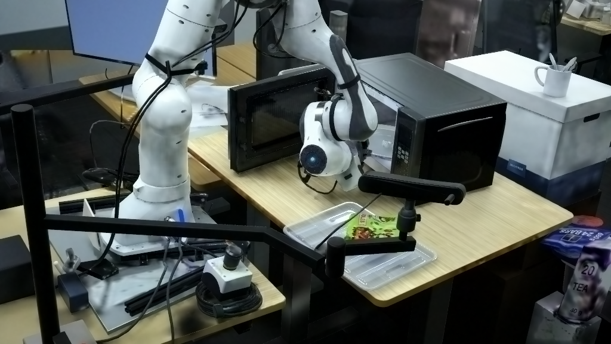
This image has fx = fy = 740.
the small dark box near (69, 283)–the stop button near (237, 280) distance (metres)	0.36
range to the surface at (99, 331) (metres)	1.49
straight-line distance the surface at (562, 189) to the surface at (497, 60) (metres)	0.52
